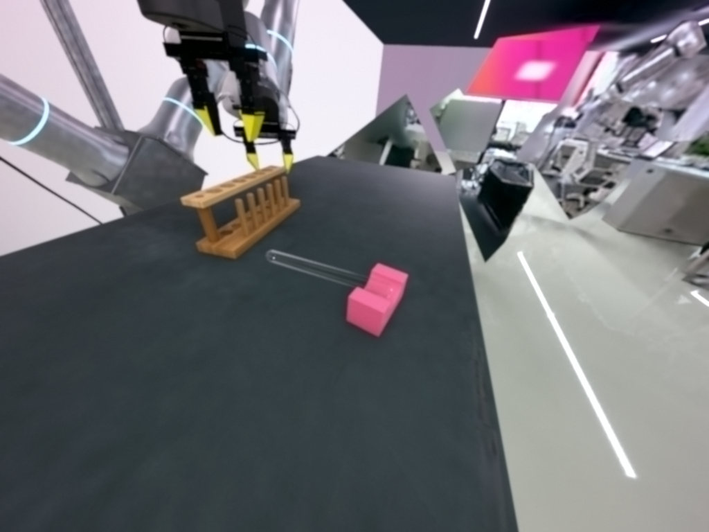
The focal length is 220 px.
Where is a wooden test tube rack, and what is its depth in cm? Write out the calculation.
Location: (250, 233)
Edge pixels: (231, 178), (255, 243)
Size in pixels = sqrt((255 - 231)^2 + (243 - 178)^2) = 69 px
Physical size ≈ 12.0 cm
Depth = focal length * physical size / size in pixels = 220 * 12.0 / 69 = 38.3 cm
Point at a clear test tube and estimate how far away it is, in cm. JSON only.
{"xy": [363, 280], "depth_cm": 26.5}
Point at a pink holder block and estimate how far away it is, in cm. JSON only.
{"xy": [376, 309], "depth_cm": 22.6}
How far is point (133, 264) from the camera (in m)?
0.310
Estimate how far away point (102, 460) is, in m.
0.147
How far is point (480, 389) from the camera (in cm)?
20.7
